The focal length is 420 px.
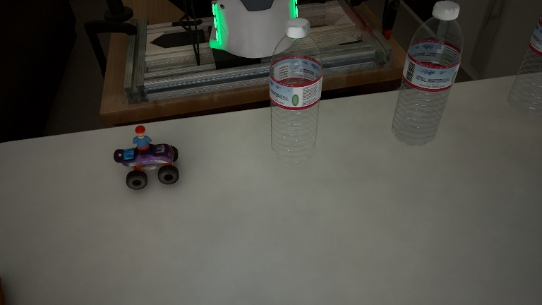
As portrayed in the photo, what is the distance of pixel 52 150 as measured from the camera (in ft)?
2.028

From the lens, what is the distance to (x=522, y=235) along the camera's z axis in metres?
0.480

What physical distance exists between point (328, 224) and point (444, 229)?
0.443 feet

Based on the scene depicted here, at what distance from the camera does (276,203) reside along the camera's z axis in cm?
52.8

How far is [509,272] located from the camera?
1.467 feet

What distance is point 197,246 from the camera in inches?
19.11

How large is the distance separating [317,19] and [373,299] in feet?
2.269

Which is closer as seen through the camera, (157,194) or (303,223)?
(303,223)

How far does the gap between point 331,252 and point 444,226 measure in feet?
0.459

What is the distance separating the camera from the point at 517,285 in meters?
0.435

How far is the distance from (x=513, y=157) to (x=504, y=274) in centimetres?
19.6

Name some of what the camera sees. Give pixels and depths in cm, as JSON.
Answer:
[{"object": "toy monster truck", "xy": [166, 174], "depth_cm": 55.1}, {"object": "small toy", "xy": [142, 142], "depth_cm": 52.9}, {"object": "clear water bottle", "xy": [438, 53], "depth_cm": 48.9}]

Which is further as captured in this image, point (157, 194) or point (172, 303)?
point (157, 194)

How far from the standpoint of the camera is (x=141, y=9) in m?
1.064

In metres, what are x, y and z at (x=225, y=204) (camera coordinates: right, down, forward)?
(-0.057, 0.066, 0.531)

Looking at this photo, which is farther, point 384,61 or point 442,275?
point 384,61

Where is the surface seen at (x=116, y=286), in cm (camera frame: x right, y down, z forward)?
(-16.7, 14.4, 45.2)

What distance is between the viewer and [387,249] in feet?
1.552
